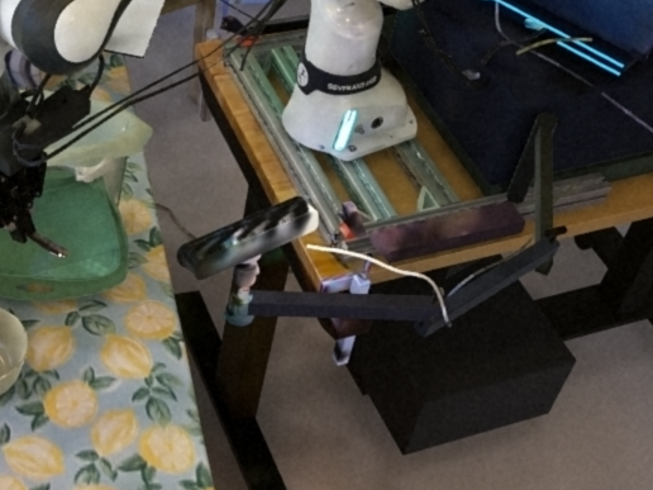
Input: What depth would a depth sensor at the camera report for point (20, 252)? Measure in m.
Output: 1.64 m
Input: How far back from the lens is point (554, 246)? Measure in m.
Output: 1.57 m
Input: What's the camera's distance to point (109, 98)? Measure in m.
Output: 2.07 m
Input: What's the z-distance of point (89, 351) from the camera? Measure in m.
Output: 1.66 m
